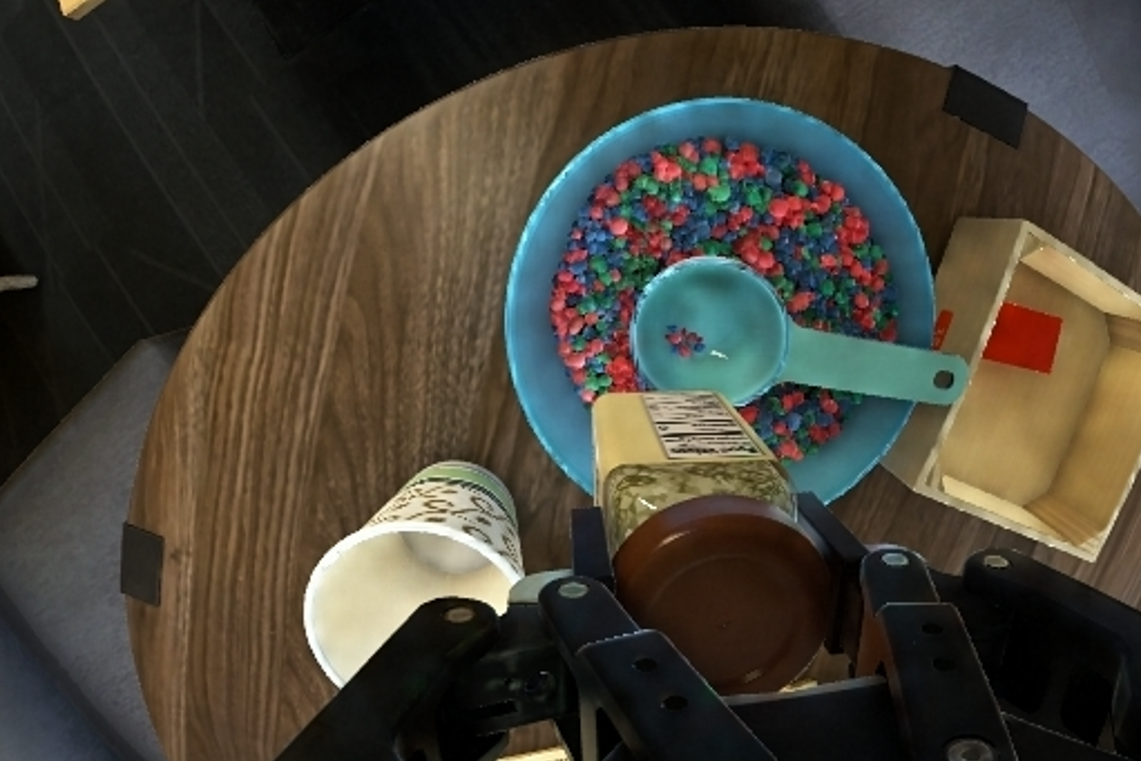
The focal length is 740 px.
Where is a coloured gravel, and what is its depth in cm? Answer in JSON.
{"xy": [746, 237], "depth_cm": 29.3}
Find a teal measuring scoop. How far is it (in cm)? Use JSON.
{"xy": [691, 340], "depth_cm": 30.7}
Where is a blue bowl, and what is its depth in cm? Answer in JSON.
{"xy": [619, 143], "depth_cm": 26.9}
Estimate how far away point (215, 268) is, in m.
1.369
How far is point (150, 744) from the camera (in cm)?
114.9
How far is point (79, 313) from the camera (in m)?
1.392
